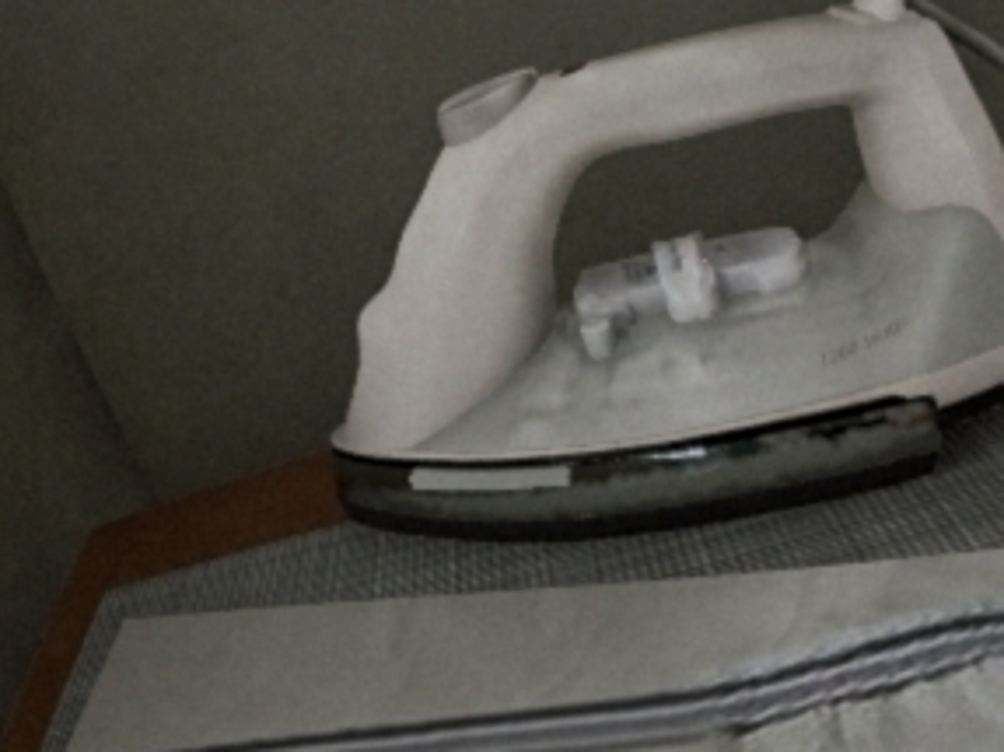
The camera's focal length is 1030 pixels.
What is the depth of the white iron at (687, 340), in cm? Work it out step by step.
Real span ≈ 13.9 cm
Edges: (609, 56), (737, 520)
Span in the image = √((737 - 609)² + (520 - 56)²) = 481 px
Distance = focal length × real span / span in the image = 1030 × 13.9 / 481 = 29.8 cm
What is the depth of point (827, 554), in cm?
27.8
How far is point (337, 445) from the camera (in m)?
0.345
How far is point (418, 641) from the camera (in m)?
0.293
